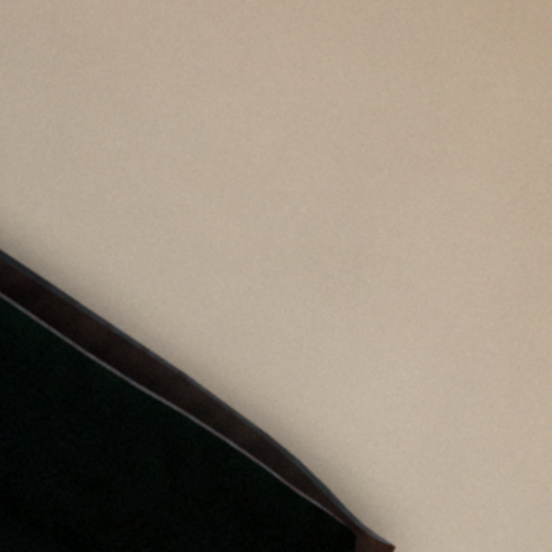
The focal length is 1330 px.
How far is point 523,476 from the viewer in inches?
6.22

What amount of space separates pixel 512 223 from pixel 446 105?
16 millimetres

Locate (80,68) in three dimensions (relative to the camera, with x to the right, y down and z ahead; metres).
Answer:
(-0.020, -0.021, 0.141)

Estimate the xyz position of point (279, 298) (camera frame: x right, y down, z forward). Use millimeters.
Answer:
(0, 3, 149)

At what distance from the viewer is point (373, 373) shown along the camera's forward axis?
15.3cm

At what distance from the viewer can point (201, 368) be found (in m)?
0.15

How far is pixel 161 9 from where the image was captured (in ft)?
0.46

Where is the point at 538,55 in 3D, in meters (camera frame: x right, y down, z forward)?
(0.029, -0.024, 0.149)

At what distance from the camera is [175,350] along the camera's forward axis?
0.15 meters

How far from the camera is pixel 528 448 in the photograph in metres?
0.16

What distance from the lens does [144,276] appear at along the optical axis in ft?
0.48

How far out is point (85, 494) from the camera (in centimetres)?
13.9

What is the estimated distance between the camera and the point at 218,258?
0.15 meters
